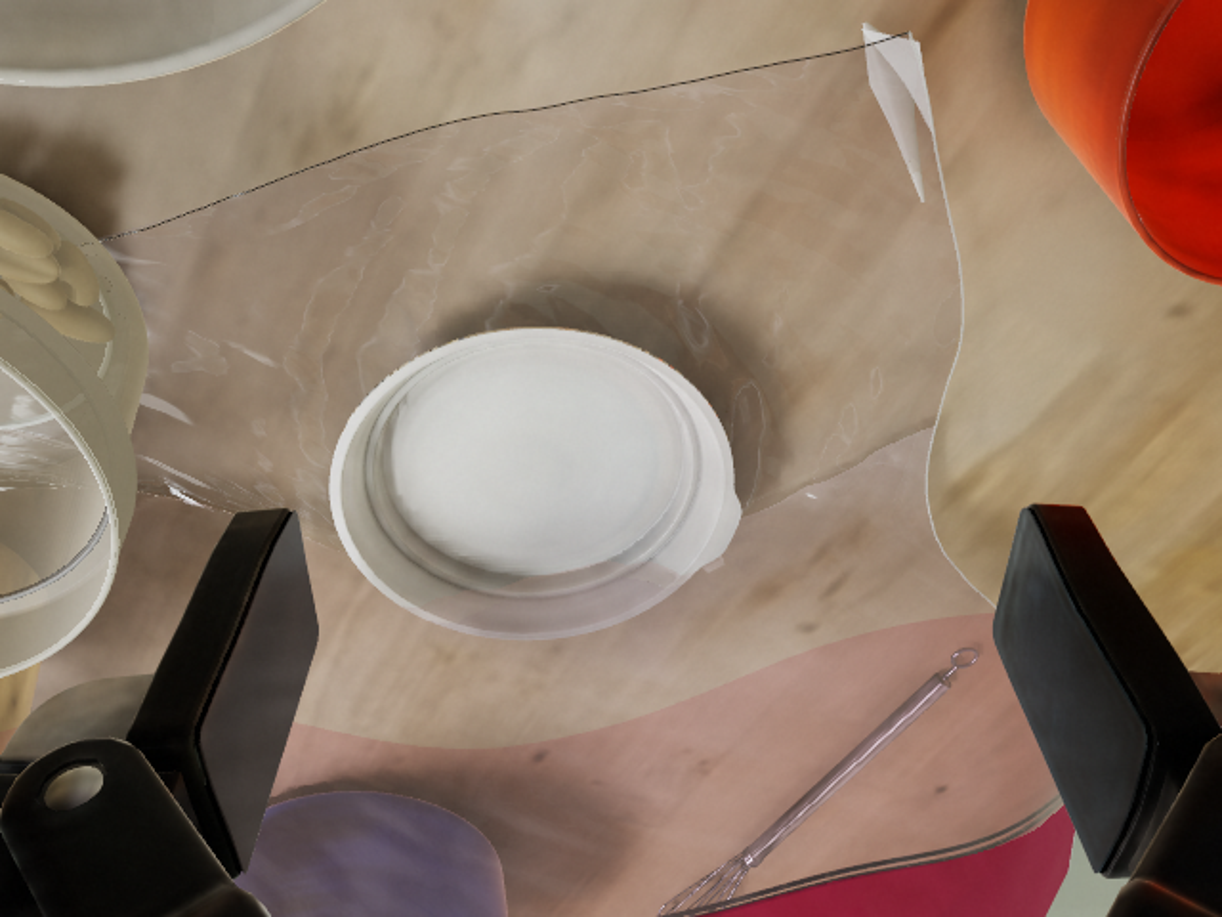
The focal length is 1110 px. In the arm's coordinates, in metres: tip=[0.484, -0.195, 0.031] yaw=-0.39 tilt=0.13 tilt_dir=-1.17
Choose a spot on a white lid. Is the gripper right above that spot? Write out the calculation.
White lid: at (539, 469)
Spot straight below the gripper: (590, 175)
Offset right in the image ≈ -0.014 m
Offset up in the image ≈ -0.076 m
Image right, in the arm's axes = (cos(yaw), sin(yaw)) = (cos(-0.39), sin(-0.39)) = (0.925, -0.380)
Image up, in the arm's axes = (-sin(yaw), cos(yaw)) = (0.380, 0.925)
Move = offset right * image right + offset up * image up = -0.014 * (0.925, -0.380) + (-0.076) * (0.380, 0.925) = (-0.042, -0.065) m
Target = tip + move = (0.484, -0.195) + (-0.042, -0.065) = (0.442, -0.260) m
Length of the move = sqrt((-0.042)^2 + (-0.065)^2) = 0.077 m
Lined up (within 0.02 m)? 0.077 >= 0.02, so no
